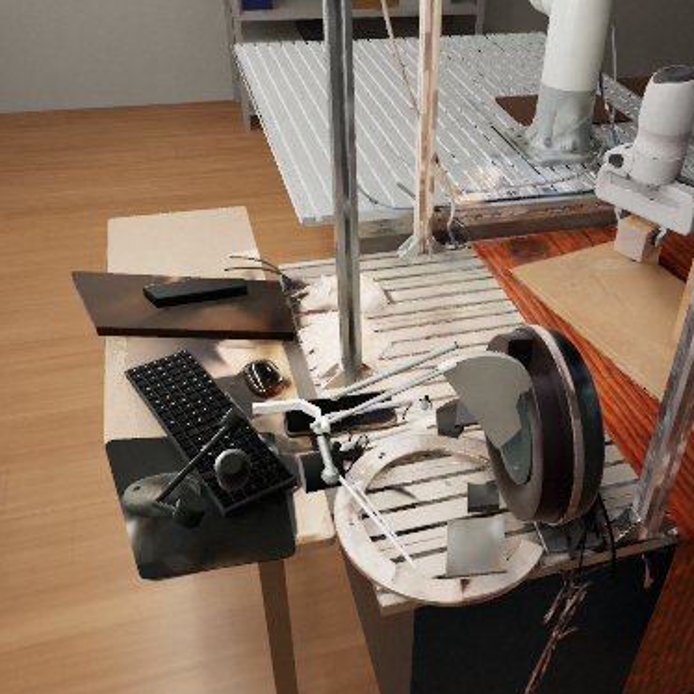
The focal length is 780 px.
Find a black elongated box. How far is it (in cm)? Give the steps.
Position in the image: (169, 294)
Opposite edges: (144, 298), (246, 283)
Size in pixels = √((246 − 144)² + (298 − 283)²) = 103 px
Actual size ≈ 17.7 cm
Depth = focal length × actual size / size in pixels = 780 × 17.7 / 103 = 134.0 cm
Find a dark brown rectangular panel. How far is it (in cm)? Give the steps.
Position in the image: (249, 320)
Opposite edges: (83, 303), (289, 312)
Size in pixels = √((289 − 83)² + (312 − 303)²) = 206 px
Actual size ≈ 36.1 cm
Depth = focal length × actual size / size in pixels = 780 × 36.1 / 206 = 136.7 cm
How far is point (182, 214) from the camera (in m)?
1.689
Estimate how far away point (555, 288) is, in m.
1.486
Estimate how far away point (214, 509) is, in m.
1.039
